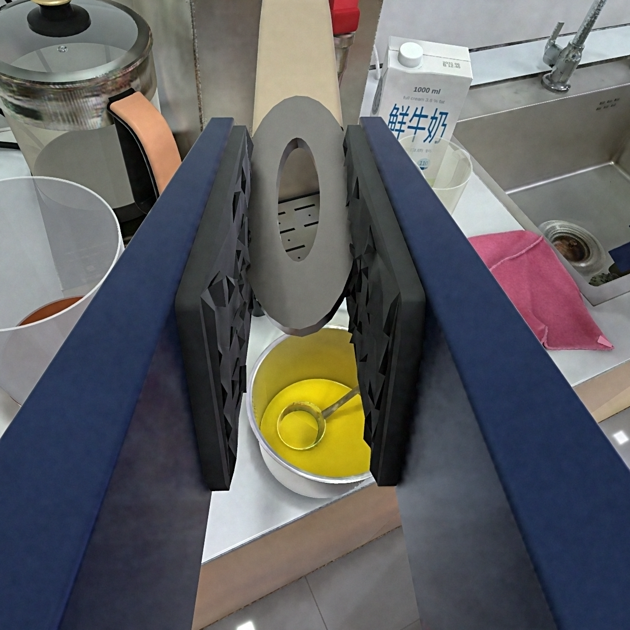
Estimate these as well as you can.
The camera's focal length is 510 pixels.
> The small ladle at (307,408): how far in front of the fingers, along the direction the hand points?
26.2 cm
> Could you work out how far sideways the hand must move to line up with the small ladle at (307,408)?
Right 0.5 cm
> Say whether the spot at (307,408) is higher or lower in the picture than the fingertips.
Lower
